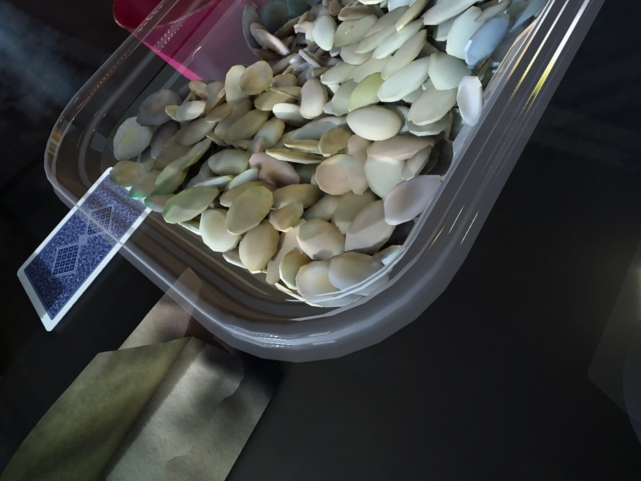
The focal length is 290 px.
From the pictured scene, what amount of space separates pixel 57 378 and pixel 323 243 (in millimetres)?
162

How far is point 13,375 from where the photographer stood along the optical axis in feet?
0.502

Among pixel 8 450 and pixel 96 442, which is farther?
pixel 8 450

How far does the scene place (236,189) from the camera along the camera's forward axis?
91mm

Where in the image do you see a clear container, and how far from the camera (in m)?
(92, 118), 0.110 m

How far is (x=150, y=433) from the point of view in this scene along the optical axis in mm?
114

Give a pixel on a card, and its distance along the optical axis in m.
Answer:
(63, 250), 0.176 m

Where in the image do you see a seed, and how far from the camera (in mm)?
[382,129], 82 mm

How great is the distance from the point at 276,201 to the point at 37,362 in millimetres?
168

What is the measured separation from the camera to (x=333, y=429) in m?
0.099

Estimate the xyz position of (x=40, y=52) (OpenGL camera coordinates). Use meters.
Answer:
(-0.314, 0.210, -0.322)

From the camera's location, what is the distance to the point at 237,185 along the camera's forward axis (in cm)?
9.3

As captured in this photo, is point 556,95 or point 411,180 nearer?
point 411,180

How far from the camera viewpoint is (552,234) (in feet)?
0.329

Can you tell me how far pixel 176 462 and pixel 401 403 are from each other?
3.41 inches

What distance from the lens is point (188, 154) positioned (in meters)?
0.106

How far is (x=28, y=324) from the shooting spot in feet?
0.538

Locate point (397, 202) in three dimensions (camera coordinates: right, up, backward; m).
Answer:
(0.020, 0.010, -0.073)

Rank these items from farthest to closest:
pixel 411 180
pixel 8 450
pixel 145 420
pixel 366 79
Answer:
pixel 8 450 → pixel 145 420 → pixel 366 79 → pixel 411 180

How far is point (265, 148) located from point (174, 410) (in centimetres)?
10.9
